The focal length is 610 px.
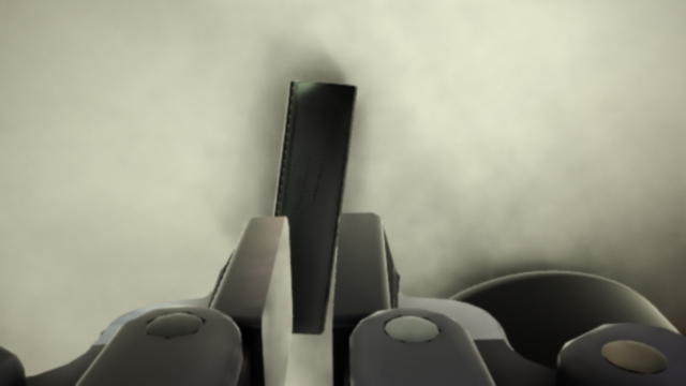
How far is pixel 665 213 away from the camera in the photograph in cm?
20.6

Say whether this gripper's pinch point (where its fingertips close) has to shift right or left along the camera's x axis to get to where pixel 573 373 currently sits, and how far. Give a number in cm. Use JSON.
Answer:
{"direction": "right", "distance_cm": 2.4}

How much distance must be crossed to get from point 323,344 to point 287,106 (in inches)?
3.83

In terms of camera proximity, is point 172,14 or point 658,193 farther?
point 658,193

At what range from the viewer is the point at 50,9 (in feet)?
0.538

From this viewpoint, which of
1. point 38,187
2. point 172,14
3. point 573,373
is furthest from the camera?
point 38,187

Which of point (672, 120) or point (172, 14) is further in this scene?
point (672, 120)

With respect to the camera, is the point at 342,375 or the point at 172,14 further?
the point at 172,14

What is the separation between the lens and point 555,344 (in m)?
0.169

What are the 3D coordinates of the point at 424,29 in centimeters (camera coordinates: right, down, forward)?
(2.3, -4.6, 17.3)

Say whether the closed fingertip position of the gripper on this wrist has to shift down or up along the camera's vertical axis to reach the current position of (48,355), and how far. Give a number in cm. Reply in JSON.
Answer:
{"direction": "down", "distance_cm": 4.3}

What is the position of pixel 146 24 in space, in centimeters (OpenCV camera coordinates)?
(-5.4, -4.6, 16.7)

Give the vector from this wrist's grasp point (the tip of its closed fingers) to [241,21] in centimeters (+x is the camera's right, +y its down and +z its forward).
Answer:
(-2.3, -6.2, 6.5)

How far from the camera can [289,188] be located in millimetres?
159

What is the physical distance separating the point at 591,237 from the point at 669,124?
4.4 centimetres

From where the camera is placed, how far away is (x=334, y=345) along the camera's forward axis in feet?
0.217

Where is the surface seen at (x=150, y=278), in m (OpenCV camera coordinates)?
(-0.064, 0.028, 0.205)

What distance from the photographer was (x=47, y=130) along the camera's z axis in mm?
179

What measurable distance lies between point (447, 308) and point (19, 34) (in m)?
0.148

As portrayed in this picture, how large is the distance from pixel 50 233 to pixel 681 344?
187 millimetres

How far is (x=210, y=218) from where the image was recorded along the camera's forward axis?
0.642 ft

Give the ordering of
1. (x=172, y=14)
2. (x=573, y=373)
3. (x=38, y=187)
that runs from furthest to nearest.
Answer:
(x=38, y=187) → (x=172, y=14) → (x=573, y=373)

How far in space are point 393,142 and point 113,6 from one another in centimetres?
8.8

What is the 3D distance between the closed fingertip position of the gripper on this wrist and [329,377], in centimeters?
13.7

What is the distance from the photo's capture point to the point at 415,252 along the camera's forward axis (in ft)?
0.678

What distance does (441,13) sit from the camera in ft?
0.561

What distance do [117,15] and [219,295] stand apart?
0.397 ft
